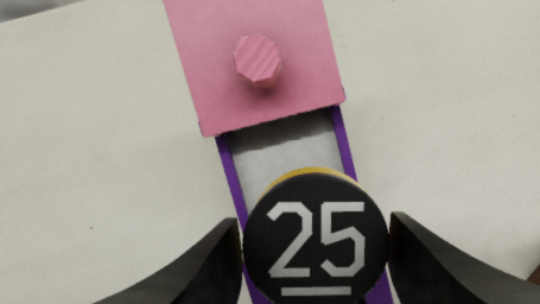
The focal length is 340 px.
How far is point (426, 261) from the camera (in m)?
0.091
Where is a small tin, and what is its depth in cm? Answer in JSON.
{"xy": [318, 234], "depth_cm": 11.5}
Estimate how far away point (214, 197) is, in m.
0.266
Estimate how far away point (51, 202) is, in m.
0.270
